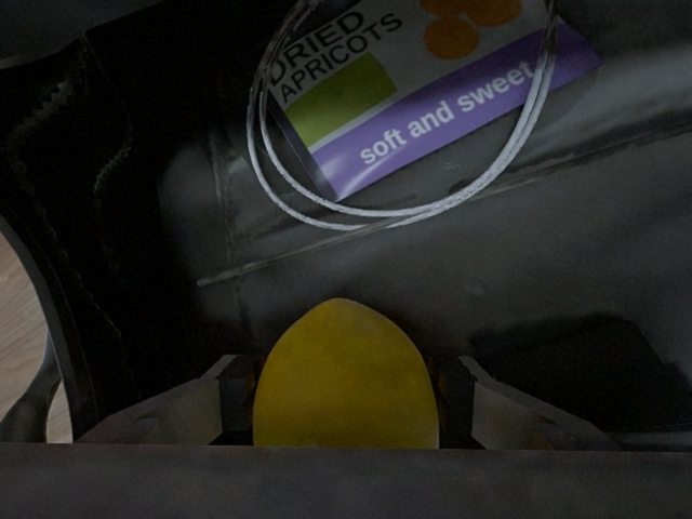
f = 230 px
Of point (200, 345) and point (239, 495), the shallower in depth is point (239, 495).
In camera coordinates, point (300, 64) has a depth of 12cm.
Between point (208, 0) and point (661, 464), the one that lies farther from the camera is point (208, 0).
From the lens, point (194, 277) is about 14cm away.
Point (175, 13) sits 16cm from the camera.
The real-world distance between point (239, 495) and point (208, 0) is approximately 25cm.
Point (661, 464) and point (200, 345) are 16cm apart.
